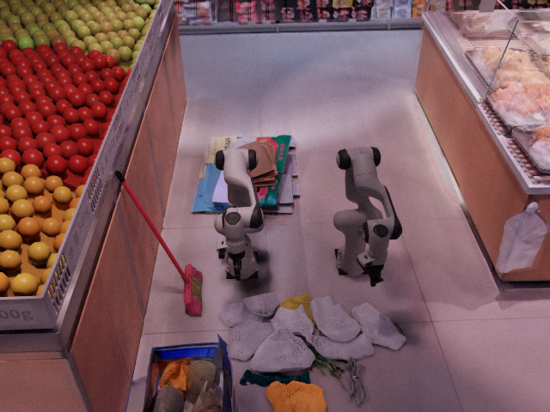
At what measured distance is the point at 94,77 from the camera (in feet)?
9.063

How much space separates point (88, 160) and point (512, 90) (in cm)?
219.5

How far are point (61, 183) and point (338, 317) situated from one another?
1.434 meters

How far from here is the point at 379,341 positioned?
8.599 feet

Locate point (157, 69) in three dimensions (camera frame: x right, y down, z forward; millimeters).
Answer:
(-721, -837, 3400)

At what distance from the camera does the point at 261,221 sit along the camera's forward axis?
8.114 ft

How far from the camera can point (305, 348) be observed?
2563mm

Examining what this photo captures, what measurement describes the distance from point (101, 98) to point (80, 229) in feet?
3.191

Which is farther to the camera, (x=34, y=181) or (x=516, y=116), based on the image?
(x=516, y=116)

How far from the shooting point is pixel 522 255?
2.658 meters

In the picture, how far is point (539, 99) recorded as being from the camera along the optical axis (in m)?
2.904

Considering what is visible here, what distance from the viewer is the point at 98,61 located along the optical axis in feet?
9.355

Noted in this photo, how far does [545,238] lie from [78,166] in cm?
211.7

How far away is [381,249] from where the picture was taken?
2.441m

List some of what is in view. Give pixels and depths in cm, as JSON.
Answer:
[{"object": "white bag", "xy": [532, 233], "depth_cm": 261.0}, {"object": "white foam fruit net", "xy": [393, 342], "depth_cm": 261.2}]

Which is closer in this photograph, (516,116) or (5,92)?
(5,92)

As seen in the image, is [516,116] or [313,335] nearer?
[313,335]

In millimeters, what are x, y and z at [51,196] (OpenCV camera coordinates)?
(-840, -34, 2076)
